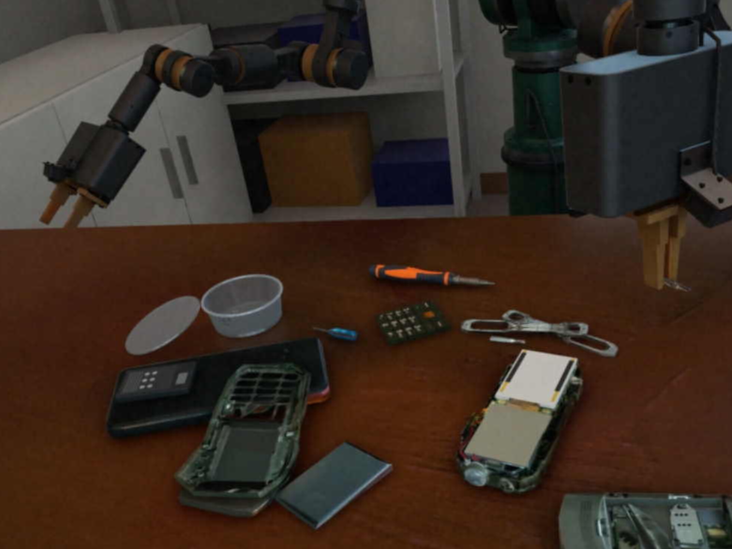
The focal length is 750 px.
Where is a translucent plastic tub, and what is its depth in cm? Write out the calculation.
Pixel: (266, 307)
Edge pixels: (207, 313), (281, 298)
Size in pixels = √((281 - 207)² + (313 - 298)²) = 76 px
Actual size ≈ 6.2 cm
Depth = focal length × actual size / size in pixels = 750 × 6.2 / 76 = 61.2 cm
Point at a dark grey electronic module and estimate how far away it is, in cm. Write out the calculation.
Pixel: (168, 375)
Edge pixels: (120, 387), (194, 377)
Size in pixels = √((194 - 120)² + (387 - 377)²) = 75 px
Actual size ≈ 5.6 cm
Depth = focal length × actual size / size in pixels = 750 × 5.6 / 75 = 56.0 cm
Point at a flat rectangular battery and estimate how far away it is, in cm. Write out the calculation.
Pixel: (346, 460)
Edge pixels: (293, 513), (370, 453)
Size in pixels = √((370 - 293)² + (513 - 453)²) = 98 px
Actual size ≈ 6.4 cm
Depth = focal length × actual size / size in pixels = 750 × 6.4 / 98 = 49.0 cm
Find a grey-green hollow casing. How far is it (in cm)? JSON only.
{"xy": [712, 547], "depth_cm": 38.8}
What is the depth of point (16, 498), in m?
0.499
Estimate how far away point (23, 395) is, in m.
0.605
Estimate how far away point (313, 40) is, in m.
2.282
